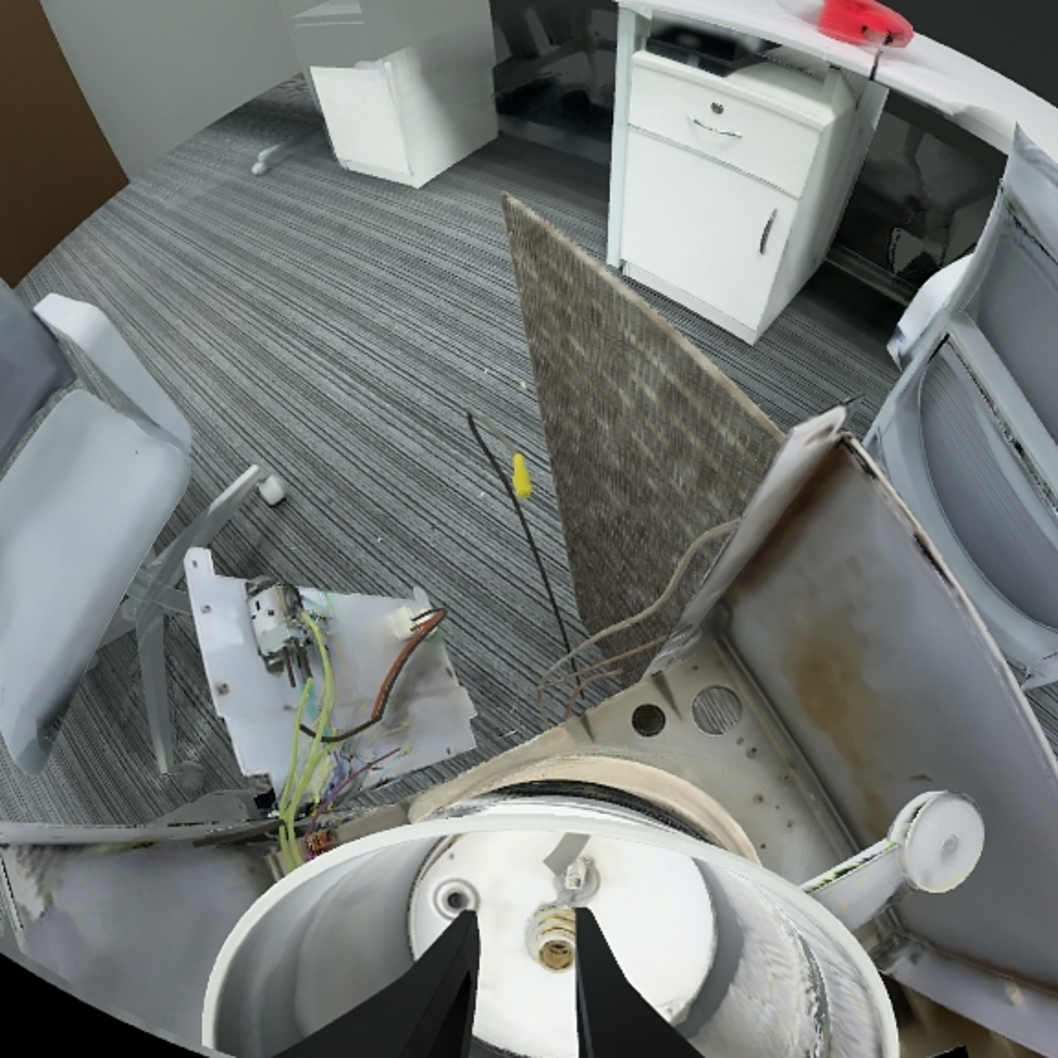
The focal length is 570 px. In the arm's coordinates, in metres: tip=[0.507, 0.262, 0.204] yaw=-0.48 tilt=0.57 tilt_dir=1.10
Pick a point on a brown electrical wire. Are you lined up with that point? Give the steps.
Brown electrical wire: pixel (438, 619)
Where the gripper would land: (550, 847)
Offset right in the image ≈ -0.111 m
Offset up in the image ≈ 0.166 m
Image right, in the arm's axes = (cos(yaw), sin(yaw)) = (cos(-0.48), sin(-0.48)) = (0.887, -0.462)
Image up, in the arm's axes = (-sin(yaw), cos(yaw)) = (0.462, 0.887)
Move = offset right × image right + offset up × image up = -0.111 × (0.887, -0.462) + 0.166 × (0.462, 0.887) = (-0.022, 0.199) m
New position = tip + move = (0.507, 0.262) + (-0.022, 0.199) = (0.485, 0.461) m
Distance to move = √((-0.022)² + 0.199²) = 0.200 m
Lined up (within 0.02 m)? 0.200 ≥ 0.02, so no
